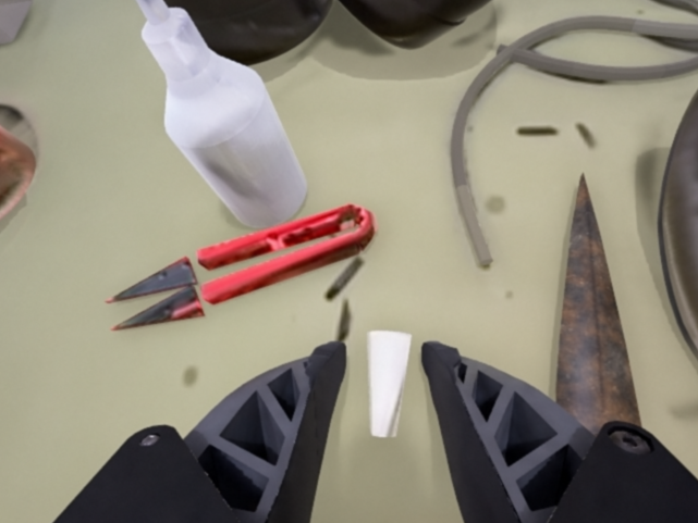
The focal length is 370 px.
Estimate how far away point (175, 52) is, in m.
0.098
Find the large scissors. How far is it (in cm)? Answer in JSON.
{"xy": [597, 393], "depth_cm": 11.4}
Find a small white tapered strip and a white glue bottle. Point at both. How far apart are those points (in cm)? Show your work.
Small white tapered strip: at (390, 371), depth: about 12.1 cm
White glue bottle: at (241, 124), depth: about 11.4 cm
Difference in the image plane: about 9.1 cm
Depth difference = 12.1 - 11.4 = 0.7 cm
Straight-line distance = sqrt(difference in the image plane^2 + depth difference^2) = sqrt(9.1^2 + 0.7^2) = 9.1 cm
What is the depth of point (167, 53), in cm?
9.8
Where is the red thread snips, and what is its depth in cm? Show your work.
Position in the image: (271, 270)
Edges: (278, 225), (294, 277)
Apparent span = sqrt((294 - 278)^2 + (277 - 225)^2) = 54 px
Actual span: about 2.3 cm
Depth = focal length * actual span / apparent span = 370 * 2.3 / 54 = 15.8 cm
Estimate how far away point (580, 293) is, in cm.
12.6
